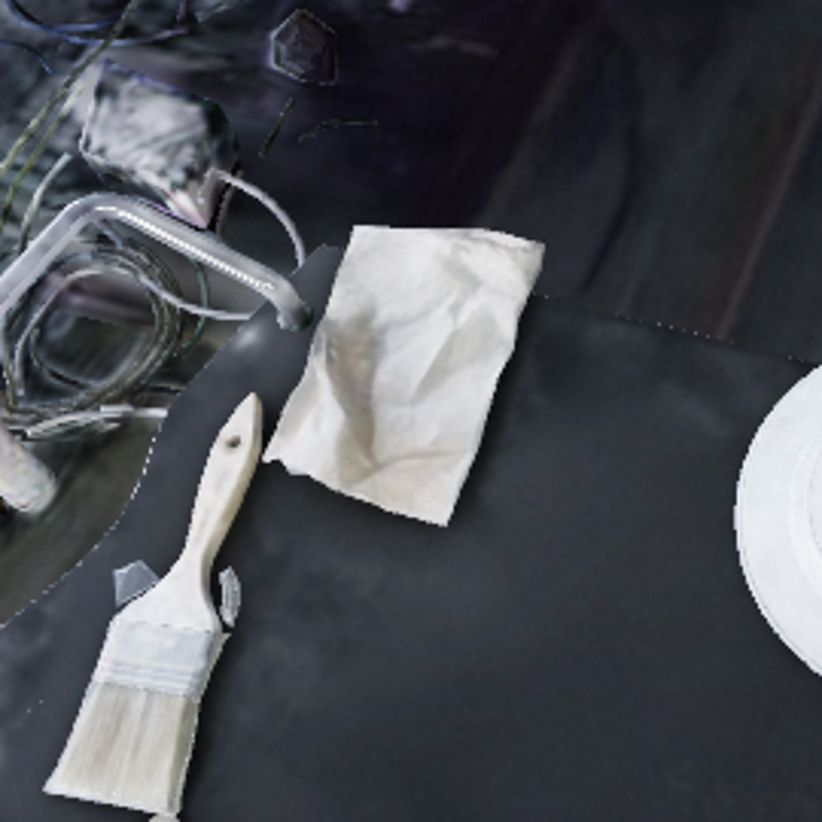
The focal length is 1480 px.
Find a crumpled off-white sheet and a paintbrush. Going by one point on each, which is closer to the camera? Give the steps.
Crumpled off-white sheet: pixel (369, 375), depth ~ 76.2 cm
Paintbrush: pixel (132, 768), depth ~ 65.7 cm
Comparison: 65.7 < 76.2
Closer to the camera: paintbrush
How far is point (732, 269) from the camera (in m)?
1.639
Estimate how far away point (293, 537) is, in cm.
72.1
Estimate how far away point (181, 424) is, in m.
0.768
